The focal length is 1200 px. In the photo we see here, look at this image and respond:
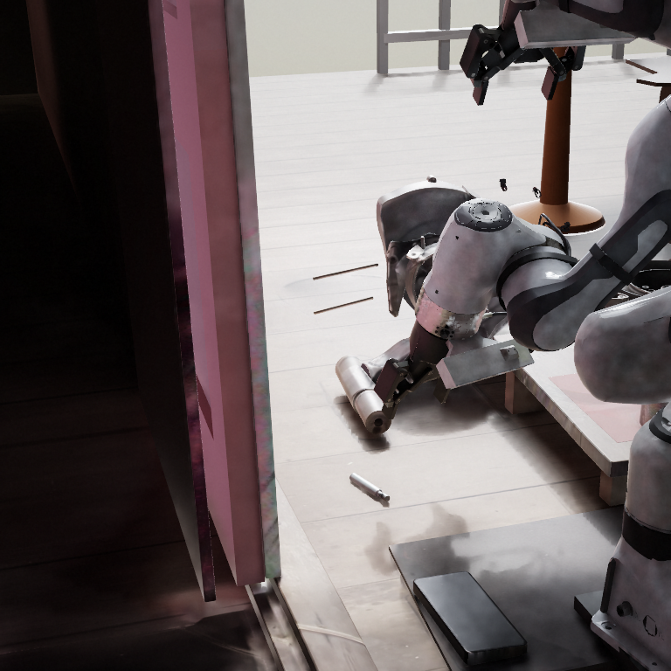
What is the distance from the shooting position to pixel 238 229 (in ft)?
4.148

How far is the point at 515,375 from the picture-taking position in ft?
6.139

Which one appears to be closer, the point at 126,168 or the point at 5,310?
the point at 126,168

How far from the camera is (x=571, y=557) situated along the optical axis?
1525mm

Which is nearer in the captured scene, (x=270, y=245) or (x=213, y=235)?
(x=213, y=235)

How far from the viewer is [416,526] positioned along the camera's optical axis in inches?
63.58

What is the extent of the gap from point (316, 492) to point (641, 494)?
546 mm

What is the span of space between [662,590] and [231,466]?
0.490 metres

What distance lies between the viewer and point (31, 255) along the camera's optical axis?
278.0 centimetres

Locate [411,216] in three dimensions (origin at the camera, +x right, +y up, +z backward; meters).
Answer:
(0.127, 0.201, -2.028)

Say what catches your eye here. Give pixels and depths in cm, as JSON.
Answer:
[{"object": "black phone", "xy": [469, 622], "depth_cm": 137.1}]

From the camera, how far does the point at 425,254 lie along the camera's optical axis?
77.70 inches

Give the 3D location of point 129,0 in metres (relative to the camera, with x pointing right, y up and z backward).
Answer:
(-0.218, 0.355, -1.276)

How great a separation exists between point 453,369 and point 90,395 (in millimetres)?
766

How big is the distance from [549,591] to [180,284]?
59.3 cm

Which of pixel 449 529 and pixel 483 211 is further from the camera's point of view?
pixel 449 529

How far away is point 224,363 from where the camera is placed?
131.7 centimetres

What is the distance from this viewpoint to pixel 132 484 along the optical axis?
1731mm
